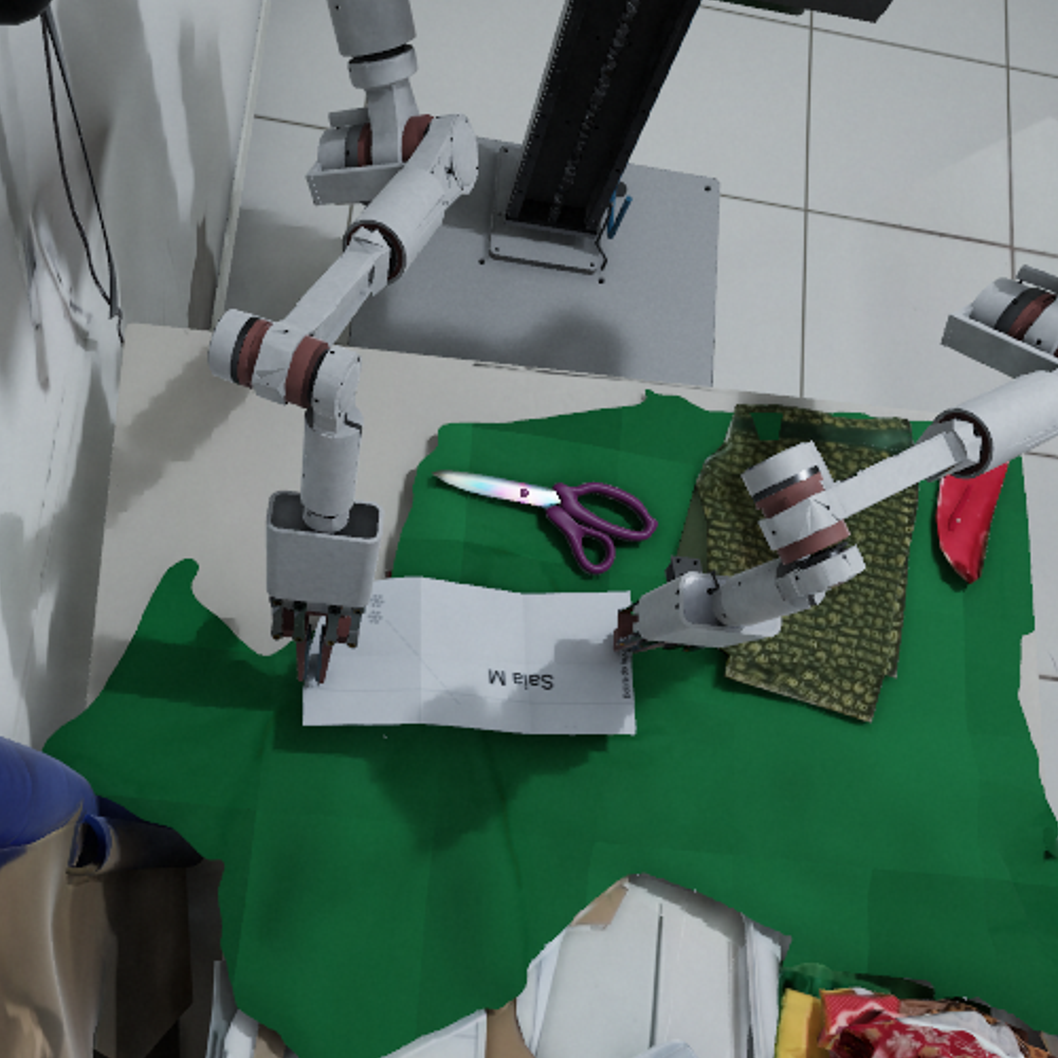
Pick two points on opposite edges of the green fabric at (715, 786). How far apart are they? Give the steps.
True span ≈ 83.5 cm
Edge pixels: (196, 851), (1034, 747)
Span in pixels = √((1034 - 196)² + (851 - 747)²) = 844 px
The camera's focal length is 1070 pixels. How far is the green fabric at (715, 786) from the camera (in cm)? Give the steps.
Depth = focal length · true span / span in pixels = 1070 · 83.5 / 844 = 105.9 cm
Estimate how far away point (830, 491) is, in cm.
68.7
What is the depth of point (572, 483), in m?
1.08
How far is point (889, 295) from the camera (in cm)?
219.6
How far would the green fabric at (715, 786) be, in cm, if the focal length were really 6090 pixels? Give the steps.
Depth = focal length · true span / span in pixels = 6090 · 83.5 / 844 = 602.5 cm
